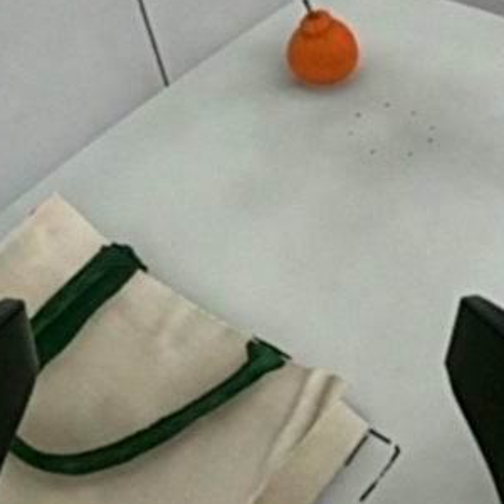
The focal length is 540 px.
What distance separates the orange from the camera in centimetres?
56.0 centimetres
What gripper opening do I need for the orange in centimetres?
7.8 centimetres
